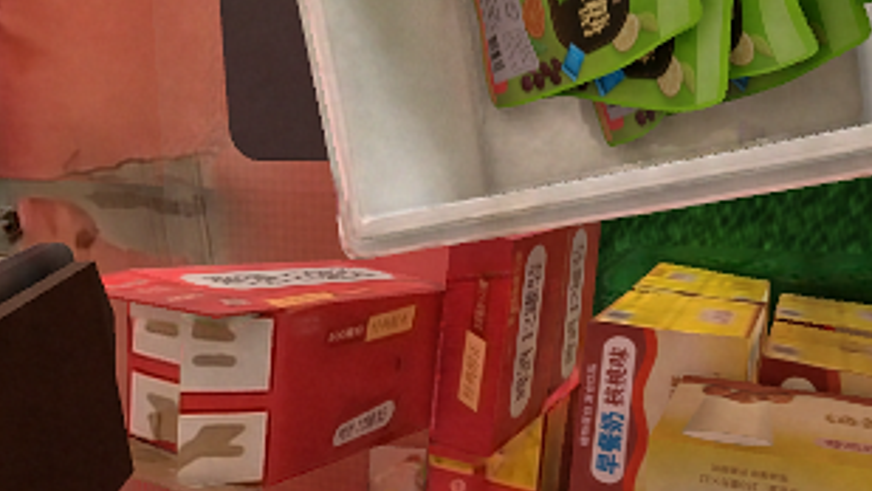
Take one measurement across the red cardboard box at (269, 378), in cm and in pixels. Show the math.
Physical size ≈ 33.5 cm
Endpoints: (127, 385), (436, 371)
Apparent size = √((436 - 127)² + (385 - 371)²) = 309 px
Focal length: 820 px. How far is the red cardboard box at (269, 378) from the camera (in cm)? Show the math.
Distance = focal length × physical size / apparent size = 820 × 33.5 / 309 = 88.9 cm
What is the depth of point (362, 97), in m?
0.417
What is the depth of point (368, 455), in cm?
154.0
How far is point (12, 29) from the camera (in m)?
1.693
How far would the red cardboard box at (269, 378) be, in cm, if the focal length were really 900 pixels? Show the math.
Distance = focal length × physical size / apparent size = 900 × 33.5 / 309 = 97.6 cm
